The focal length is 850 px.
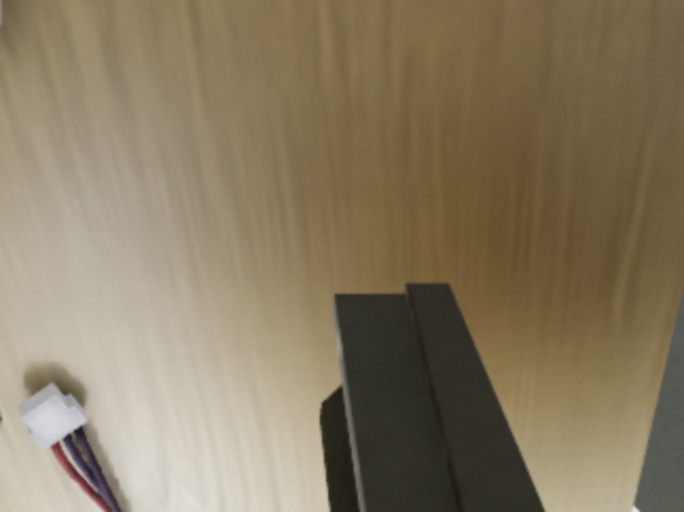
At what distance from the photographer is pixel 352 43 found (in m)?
0.124

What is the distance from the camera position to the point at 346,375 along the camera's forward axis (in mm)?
82

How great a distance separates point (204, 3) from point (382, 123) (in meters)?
0.033

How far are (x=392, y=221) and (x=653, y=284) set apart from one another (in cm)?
5.0

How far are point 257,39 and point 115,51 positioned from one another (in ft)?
0.068

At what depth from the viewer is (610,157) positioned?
142mm

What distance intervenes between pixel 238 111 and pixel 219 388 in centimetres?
5.9

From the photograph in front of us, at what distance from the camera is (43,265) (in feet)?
0.460

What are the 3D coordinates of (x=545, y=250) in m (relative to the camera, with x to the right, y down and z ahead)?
(0.034, -0.001, 0.152)

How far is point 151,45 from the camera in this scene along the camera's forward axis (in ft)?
0.393

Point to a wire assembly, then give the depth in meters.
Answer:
(54,409), 0.154 meters

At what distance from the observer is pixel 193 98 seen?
0.412 ft

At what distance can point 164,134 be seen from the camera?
0.422 ft

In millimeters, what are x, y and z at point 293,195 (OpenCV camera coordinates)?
(-8, -10, 138)

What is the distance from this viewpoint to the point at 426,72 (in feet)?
0.422
